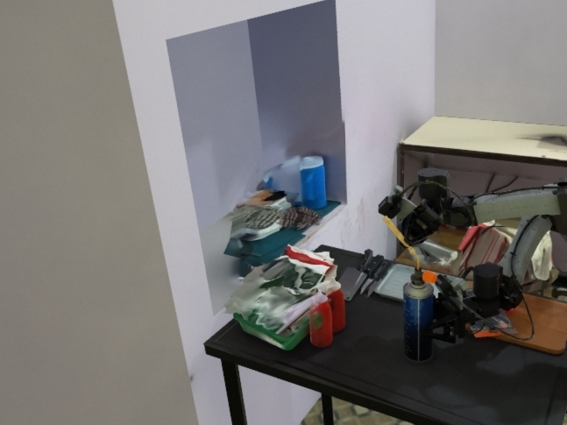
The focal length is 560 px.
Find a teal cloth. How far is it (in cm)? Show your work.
Position in the image: (265, 255)
Opposite edges: (226, 254), (296, 243)
Size in the image = sqrt((296 - 226)^2 + (254 - 243)^2) = 71 px
Physical size: about 22.5 cm
Distance from the camera = focal length * physical size / size in the image = 560 * 22.5 / 71 = 177.5 cm
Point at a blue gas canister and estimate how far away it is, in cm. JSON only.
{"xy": [419, 313], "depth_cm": 123.5}
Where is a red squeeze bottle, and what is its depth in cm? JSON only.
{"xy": [323, 325], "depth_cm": 134.4}
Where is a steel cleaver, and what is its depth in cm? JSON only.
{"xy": [352, 279], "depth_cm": 162.1}
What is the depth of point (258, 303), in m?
1.44
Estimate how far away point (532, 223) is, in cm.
137.3
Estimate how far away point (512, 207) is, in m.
1.26
